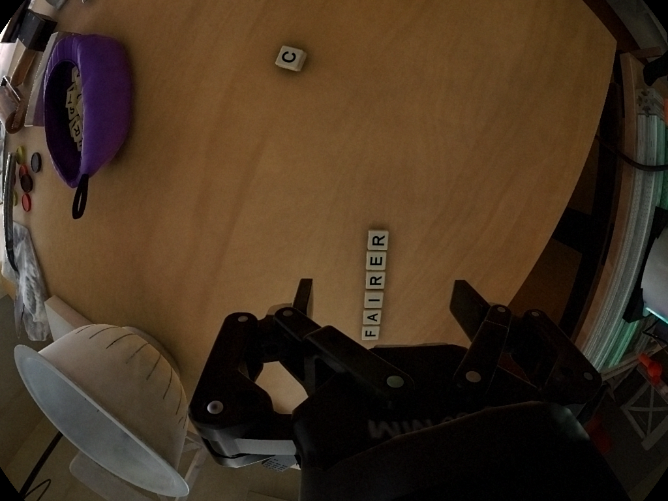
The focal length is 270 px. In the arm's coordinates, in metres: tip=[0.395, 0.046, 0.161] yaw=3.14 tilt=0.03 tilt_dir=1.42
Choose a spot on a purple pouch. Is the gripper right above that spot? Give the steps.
Purple pouch: pixel (106, 140)
Spot straight below the gripper: (367, 240)
Error right in the picture: about -0.251 m
Error up in the picture: about 0.111 m
Picture right, in the arm's axes = (cos(yaw), sin(yaw)) = (cos(3.14), sin(3.14)) = (-1.000, 0.002)
Picture up, in the arm's axes = (-sin(yaw), cos(yaw)) = (-0.002, -1.000)
Move = error right * picture right + error up * picture up = -0.251 * (-1.000, 0.002) + 0.111 * (-0.002, -1.000) = (0.251, -0.112) m
New position = tip + move = (0.395, 0.046) + (0.251, -0.112) = (0.646, -0.066) m
Length of the move = sqrt(0.251^2 + (-0.112)^2) = 0.275 m
Lined up (within 0.02 m)? 0.275 >= 0.02, so no
